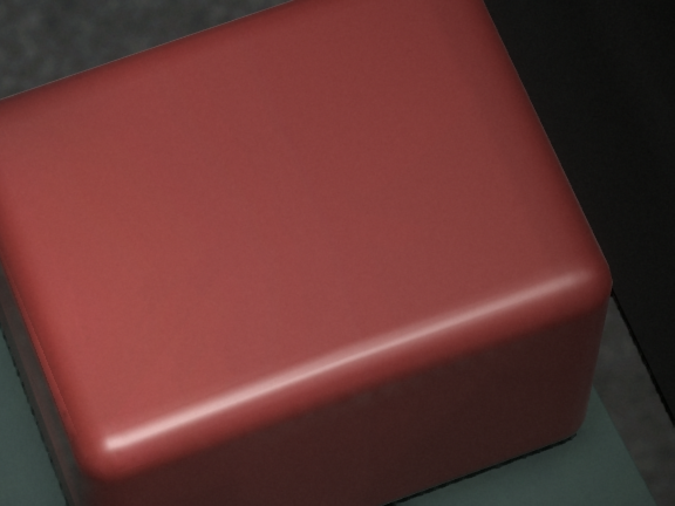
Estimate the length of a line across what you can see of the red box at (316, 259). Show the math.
Actual span ~ 9.7 cm
Edges: (15, 361), (565, 175)
Apparent span = sqrt((565 - 15)**2 + (361 - 175)**2) = 581 px
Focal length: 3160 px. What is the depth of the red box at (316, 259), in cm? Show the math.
Distance = focal length * actual span / apparent span = 3160 * 9.7 / 581 = 52.8 cm
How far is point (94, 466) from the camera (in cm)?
51.2
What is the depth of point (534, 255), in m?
0.52
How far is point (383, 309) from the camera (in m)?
0.52
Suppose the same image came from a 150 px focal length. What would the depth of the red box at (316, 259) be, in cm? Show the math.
Distance = focal length * actual span / apparent span = 150 * 9.7 / 581 = 2.5 cm
